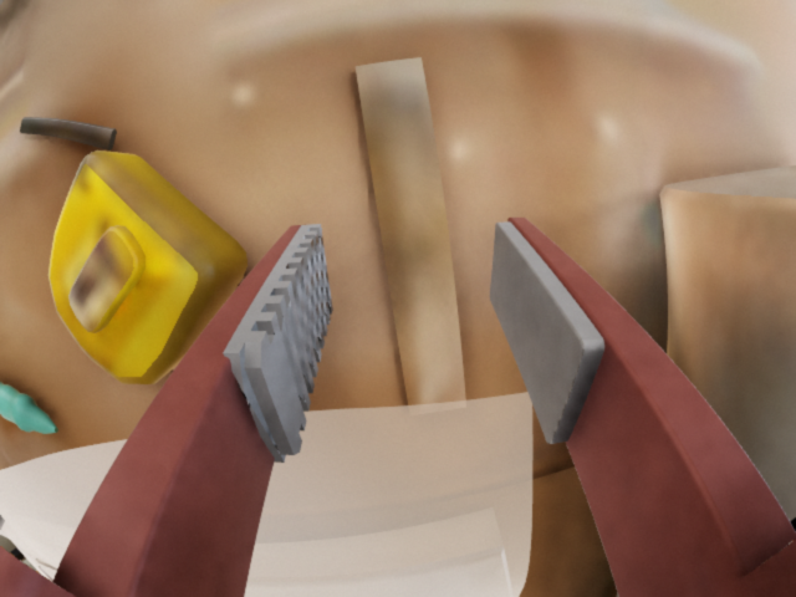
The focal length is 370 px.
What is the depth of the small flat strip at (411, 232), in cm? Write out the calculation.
Real size ≈ 1.8 cm
Edge pixels: (382, 237), (447, 227)
Apparent size = √((447 - 382)² + (237 - 227)²) = 66 px
Distance from the camera = focal length · real size / apparent size = 370 · 1.8 / 66 = 10.1 cm
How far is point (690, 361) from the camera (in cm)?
7.6
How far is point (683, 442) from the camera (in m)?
0.022
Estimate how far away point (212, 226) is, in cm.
9.3
